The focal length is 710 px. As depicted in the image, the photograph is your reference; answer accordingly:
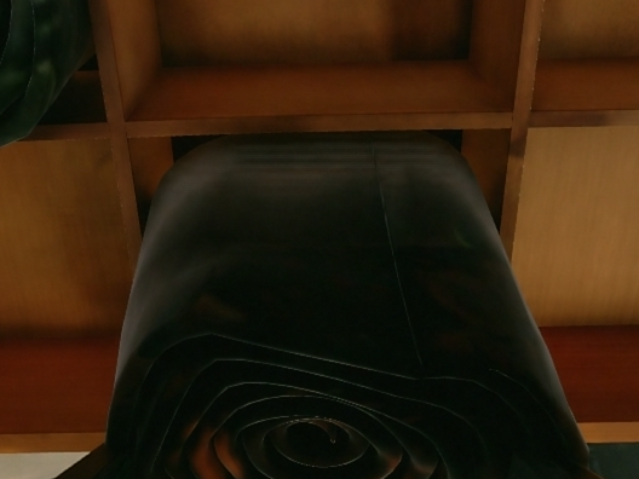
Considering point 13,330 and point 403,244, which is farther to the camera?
point 13,330

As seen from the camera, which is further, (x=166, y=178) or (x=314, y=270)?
(x=166, y=178)

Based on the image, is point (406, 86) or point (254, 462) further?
point (406, 86)

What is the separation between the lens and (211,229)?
130 millimetres

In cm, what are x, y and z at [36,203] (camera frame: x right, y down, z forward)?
(-8.2, -1.0, 20.4)

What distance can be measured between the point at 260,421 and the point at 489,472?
0.042 m

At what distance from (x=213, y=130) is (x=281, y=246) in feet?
0.125

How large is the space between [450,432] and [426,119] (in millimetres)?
64

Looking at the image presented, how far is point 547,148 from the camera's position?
19.9 centimetres

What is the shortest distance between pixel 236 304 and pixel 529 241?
134 millimetres

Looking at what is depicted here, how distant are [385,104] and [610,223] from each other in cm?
9.4

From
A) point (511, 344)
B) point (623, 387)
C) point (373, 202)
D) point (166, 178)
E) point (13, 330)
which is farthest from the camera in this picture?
point (13, 330)

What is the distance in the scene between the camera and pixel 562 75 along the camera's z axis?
0.565 feet

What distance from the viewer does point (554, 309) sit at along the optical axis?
223 mm

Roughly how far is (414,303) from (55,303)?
0.480 feet

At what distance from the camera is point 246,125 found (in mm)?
148

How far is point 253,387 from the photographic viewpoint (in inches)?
4.72

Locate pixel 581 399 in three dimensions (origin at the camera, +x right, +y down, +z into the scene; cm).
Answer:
(7.1, 4.4, 19.5)

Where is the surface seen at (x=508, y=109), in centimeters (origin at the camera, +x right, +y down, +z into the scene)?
(3.9, -2.7, 14.9)

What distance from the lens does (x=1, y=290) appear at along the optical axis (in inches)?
8.54

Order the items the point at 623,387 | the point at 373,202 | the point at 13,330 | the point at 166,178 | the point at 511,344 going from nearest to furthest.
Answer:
the point at 511,344 → the point at 373,202 → the point at 166,178 → the point at 623,387 → the point at 13,330

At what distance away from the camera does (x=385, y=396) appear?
0.372 feet

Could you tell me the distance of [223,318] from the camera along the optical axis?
9.8cm
